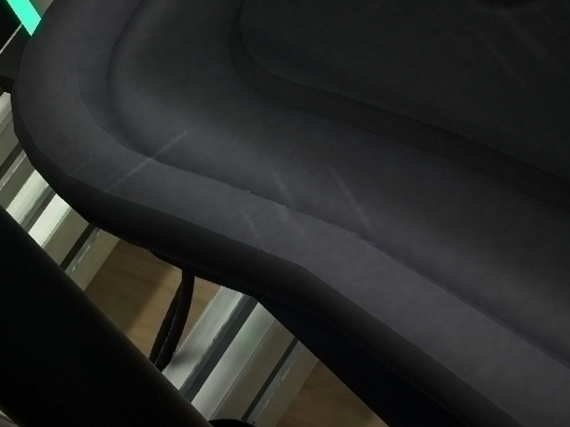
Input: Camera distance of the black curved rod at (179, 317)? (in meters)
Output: From the lens, the black curved rod at (179, 317) is about 0.690 meters away.
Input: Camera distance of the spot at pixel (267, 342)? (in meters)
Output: From the lens, the spot at pixel (267, 342) is about 0.690 meters away.
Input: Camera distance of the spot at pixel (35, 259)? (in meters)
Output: From the lens, the spot at pixel (35, 259) is about 0.502 meters away.
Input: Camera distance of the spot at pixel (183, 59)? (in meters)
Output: From the lens, the spot at pixel (183, 59) is about 0.505 meters away.
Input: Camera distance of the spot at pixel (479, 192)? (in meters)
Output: From the lens, the spot at pixel (479, 192) is about 0.429 meters away.
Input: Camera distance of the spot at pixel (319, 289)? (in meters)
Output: From the lens, the spot at pixel (319, 289) is about 0.424 meters away.
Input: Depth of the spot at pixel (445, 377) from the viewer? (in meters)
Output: Seen from the camera, the spot at pixel (445, 377) lies at a depth of 0.392 meters.
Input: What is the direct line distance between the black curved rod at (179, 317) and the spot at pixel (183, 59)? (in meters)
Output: The Euclidean distance from the black curved rod at (179, 317) to the spot at pixel (183, 59) measures 0.205 meters.
